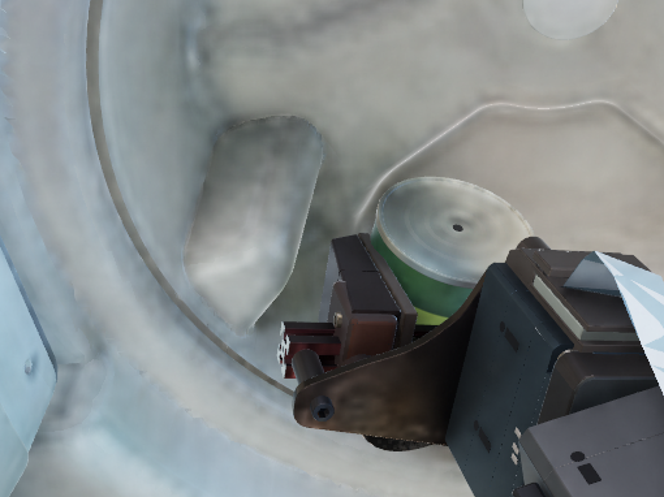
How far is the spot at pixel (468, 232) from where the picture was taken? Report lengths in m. 0.246
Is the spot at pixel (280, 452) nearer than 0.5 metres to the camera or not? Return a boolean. true
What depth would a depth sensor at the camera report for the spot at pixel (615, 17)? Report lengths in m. 0.261
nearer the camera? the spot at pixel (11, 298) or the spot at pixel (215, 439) spot at pixel (11, 298)
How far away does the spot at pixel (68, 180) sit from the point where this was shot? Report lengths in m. 0.205
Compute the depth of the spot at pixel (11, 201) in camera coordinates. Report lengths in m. 0.201
